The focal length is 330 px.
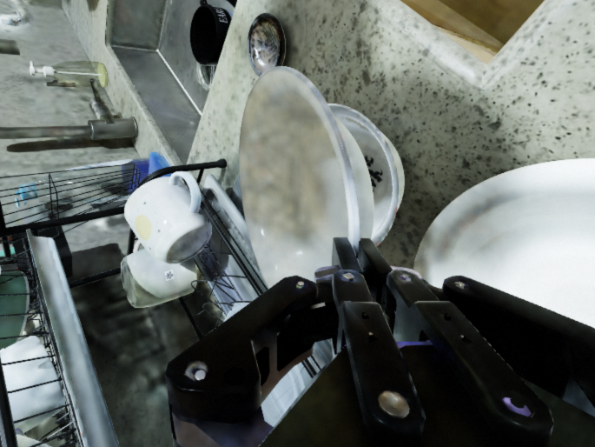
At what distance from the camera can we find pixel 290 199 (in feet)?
0.997

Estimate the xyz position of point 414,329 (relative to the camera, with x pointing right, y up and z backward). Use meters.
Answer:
(0.035, -0.031, -0.106)

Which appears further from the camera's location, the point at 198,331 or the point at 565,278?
the point at 198,331

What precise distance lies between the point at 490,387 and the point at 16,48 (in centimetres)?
77.7

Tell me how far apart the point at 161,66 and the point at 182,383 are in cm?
104.1

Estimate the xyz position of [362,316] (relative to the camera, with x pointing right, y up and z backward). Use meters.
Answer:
(0.018, -0.025, -0.096)

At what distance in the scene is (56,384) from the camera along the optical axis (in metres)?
0.337

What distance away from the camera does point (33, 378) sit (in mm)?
325

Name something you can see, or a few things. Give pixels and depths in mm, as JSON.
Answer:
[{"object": "soap dispenser", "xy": [79, 76], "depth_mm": 829}]

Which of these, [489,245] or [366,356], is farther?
[489,245]

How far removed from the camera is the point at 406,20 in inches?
11.64

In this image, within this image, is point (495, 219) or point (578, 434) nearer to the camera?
point (578, 434)

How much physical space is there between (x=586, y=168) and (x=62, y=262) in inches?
25.00

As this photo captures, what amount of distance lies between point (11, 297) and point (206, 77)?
672 mm

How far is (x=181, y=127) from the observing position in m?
0.789

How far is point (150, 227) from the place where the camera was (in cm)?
44.0

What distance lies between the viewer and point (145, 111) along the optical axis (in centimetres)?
76.4

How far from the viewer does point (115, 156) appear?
796mm
